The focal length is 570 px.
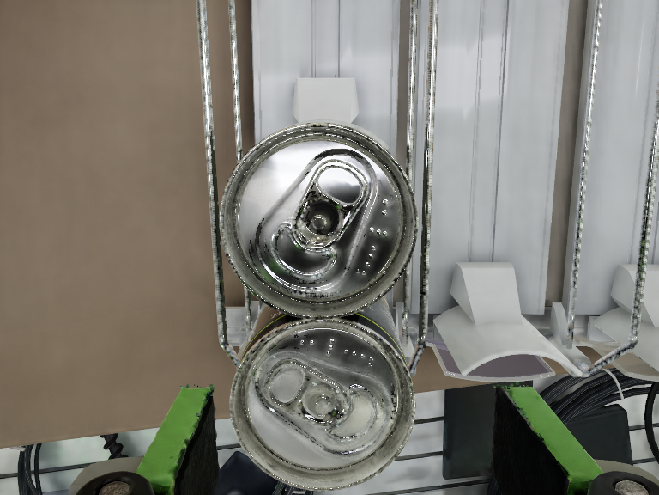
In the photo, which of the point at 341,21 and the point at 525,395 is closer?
the point at 525,395

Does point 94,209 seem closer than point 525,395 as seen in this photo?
No

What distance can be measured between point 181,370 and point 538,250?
0.186 metres

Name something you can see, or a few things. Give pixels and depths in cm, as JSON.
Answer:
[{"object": "black soda can", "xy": [281, 393], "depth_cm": 16.2}]

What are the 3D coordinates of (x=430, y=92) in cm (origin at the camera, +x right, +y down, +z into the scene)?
(3.2, -5.0, 18.2)

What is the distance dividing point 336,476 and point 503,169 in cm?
15.8

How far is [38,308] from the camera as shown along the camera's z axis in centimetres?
28.5

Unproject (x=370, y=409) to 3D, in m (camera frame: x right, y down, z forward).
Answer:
(0.012, 0.046, 0.163)

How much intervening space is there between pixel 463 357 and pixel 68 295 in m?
0.194

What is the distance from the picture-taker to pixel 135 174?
10.68 inches

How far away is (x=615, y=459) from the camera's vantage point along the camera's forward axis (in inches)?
17.46

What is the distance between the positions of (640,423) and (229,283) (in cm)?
36.0

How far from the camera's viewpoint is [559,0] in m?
0.245

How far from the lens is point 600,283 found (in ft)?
0.886

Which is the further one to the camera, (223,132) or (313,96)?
(223,132)

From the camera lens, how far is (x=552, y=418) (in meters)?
0.116

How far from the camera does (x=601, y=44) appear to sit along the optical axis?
0.248m

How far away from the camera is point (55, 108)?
265mm
